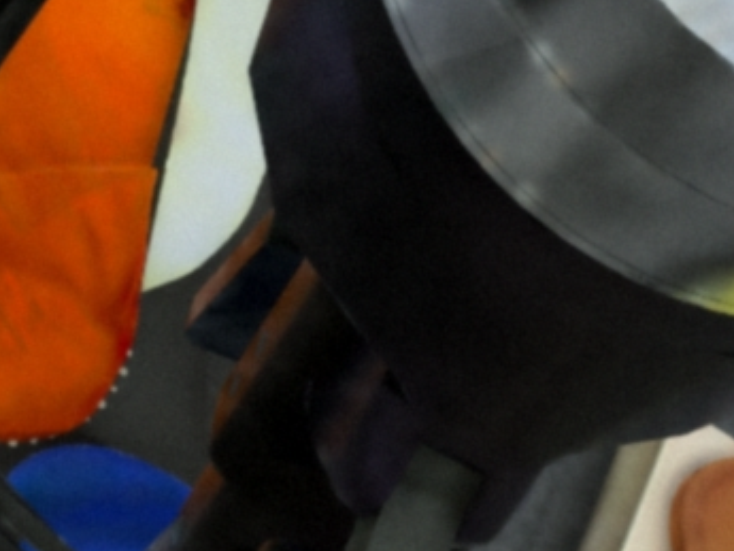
<question>How far is pixel (x=594, y=452) from me, looking through this camera? Tell me briefly.</question>
<answer>Its depth is about 34.0 in.</answer>
<question>How distant is pixel (x=481, y=401) from pixel (x=439, y=205)? Tell me briefly.</question>
<answer>approx 1.3 in</answer>
<question>I'd like to know which is nearer the camera: pixel (x=439, y=205) or pixel (x=47, y=107). Tell me briefly.</question>
<answer>Pixel (x=439, y=205).</answer>
<question>how far between pixel (x=313, y=122) and pixel (x=428, y=88)
Tell me briefly.</question>
<answer>1.7 in or so.</answer>
<question>How far away does pixel (x=481, y=401) sit from the point where this was shot? Tell me briefly.</question>
<answer>Estimated at 23.3 in.</answer>
